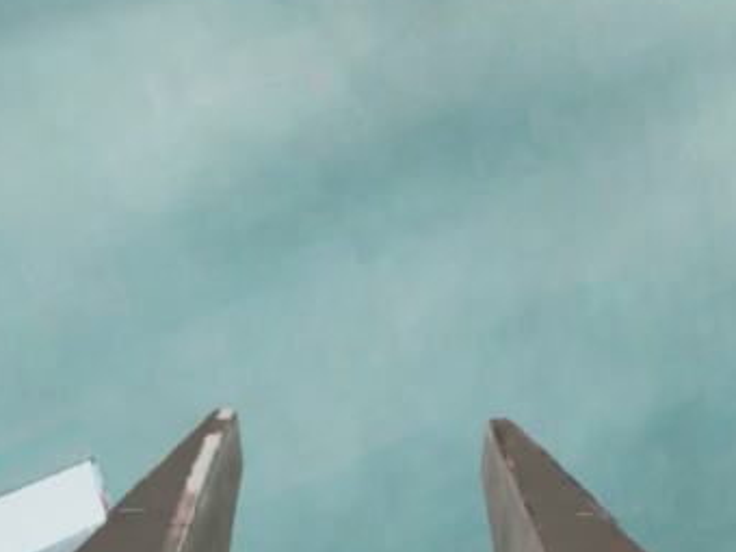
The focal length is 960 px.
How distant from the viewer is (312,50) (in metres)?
0.250

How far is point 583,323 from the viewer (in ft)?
1.030

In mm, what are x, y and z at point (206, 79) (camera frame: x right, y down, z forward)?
(-40, -48, 239)

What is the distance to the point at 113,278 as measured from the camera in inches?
9.49

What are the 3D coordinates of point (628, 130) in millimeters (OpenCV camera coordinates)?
(82, -45, 302)

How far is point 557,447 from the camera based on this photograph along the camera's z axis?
323 mm

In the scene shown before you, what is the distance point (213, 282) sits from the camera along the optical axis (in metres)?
0.253

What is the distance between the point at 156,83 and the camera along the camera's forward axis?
0.234 metres

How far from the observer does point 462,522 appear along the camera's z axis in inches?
12.29

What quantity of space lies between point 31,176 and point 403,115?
0.326 feet

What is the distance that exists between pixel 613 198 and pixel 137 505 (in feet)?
0.709

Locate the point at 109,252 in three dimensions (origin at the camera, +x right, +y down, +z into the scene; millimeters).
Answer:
(-64, -6, 239)

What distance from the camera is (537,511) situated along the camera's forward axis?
128mm

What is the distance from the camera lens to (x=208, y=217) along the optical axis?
248mm

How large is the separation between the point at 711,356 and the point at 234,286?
7.24 inches
